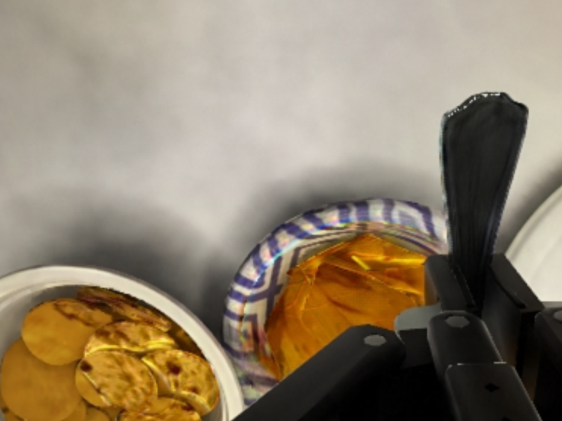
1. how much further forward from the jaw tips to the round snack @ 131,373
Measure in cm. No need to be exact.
10 cm.
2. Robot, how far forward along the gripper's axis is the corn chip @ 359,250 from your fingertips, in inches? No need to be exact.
5 in.
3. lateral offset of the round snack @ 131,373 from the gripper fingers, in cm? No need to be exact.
Left 14 cm.
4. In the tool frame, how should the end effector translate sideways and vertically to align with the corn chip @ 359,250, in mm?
Left 22 mm, down 39 mm.
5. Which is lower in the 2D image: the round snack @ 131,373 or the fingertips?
The round snack @ 131,373.
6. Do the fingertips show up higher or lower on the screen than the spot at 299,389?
Higher.
